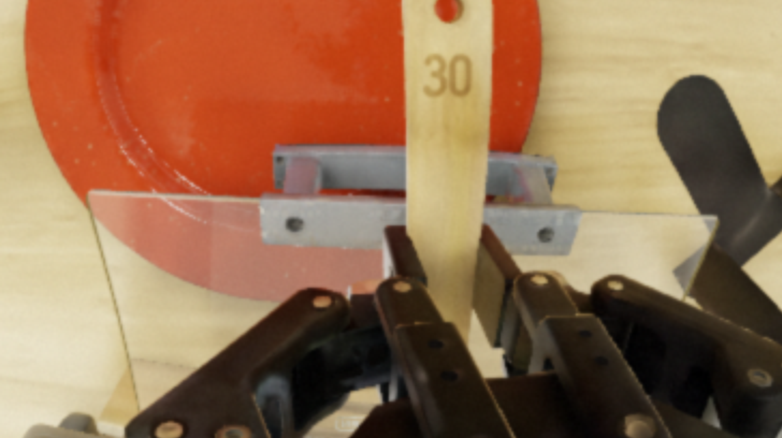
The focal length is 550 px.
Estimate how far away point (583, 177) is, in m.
0.28
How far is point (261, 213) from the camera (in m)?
0.22
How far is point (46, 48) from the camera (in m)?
0.25
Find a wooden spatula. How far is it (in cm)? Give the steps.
Position in the image: (445, 166)
Edge pixels: (406, 144), (487, 144)
Apparent size = 487 − 406 = 81 px
Real size ≈ 2.2 cm
Distance from the camera = focal length × real size / apparent size = 550 × 2.2 / 81 = 14.9 cm
